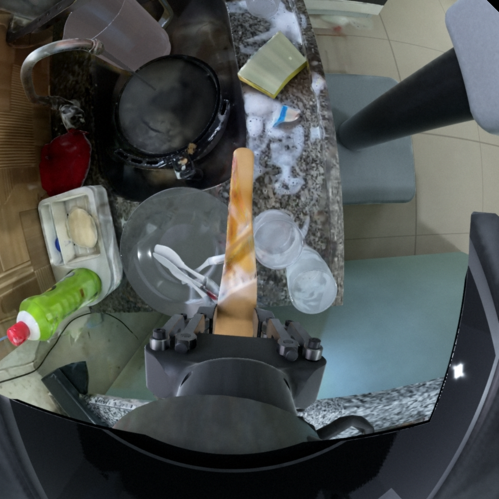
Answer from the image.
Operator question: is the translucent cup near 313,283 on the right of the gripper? yes
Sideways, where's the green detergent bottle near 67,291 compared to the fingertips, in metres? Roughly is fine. left 0.27
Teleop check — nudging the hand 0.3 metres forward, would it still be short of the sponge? no
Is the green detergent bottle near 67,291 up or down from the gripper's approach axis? down
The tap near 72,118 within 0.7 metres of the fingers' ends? yes
